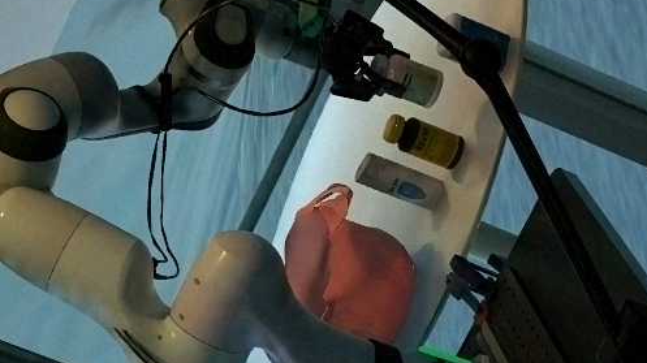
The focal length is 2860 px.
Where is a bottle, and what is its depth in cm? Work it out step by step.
Position in the image: (436, 148)
Endpoints: (402, 132), (462, 155)
Span in the image = √((462 - 402)² + (155 - 132)²) = 64 px
Real span ≈ 9.1 cm
Distance from the camera = focal length × real span / span in the image = 2860 × 9.1 / 64 = 406.7 cm
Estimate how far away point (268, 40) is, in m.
3.826
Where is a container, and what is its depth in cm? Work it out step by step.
Position in the image: (422, 86)
Endpoints: (384, 70), (439, 92)
Span in the image = √((439 - 384)² + (92 - 70)²) = 59 px
Real span ≈ 8.2 cm
Distance from the camera = focal length × real span / span in the image = 2860 × 8.2 / 59 = 397.5 cm
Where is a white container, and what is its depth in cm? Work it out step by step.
Position in the image: (414, 181)
Endpoints: (380, 174), (439, 197)
Span in the image = √((439 - 380)² + (197 - 174)²) = 63 px
Real span ≈ 9.2 cm
Distance from the camera = focal length × real span / span in the image = 2860 × 9.2 / 63 = 417.7 cm
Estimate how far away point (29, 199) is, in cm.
340.4
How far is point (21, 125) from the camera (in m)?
3.413
